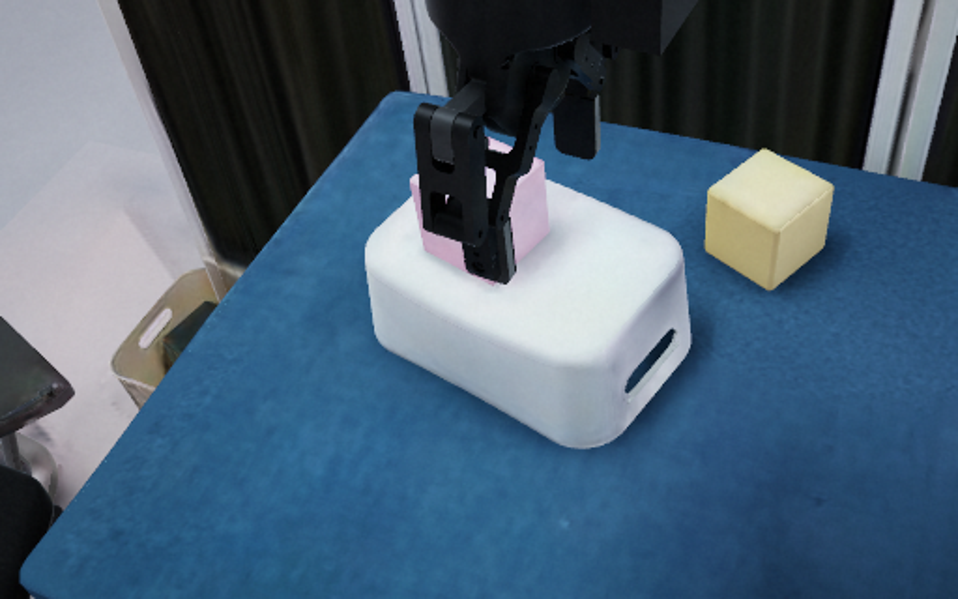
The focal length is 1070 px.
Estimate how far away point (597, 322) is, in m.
0.745
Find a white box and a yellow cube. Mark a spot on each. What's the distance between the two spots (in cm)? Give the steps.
White box: pixel (575, 307), depth ≈ 75.7 cm
Yellow cube: pixel (766, 203), depth ≈ 83.7 cm
Offset in the image plane ≈ 17.6 cm
Depth offset = 83.7 − 75.7 = 8.0 cm
Distance = √(offset in the image plane² + depth offset²) = √(17.6² + 8.0²) = 19.3 cm
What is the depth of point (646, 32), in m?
0.354
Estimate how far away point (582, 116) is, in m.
0.516
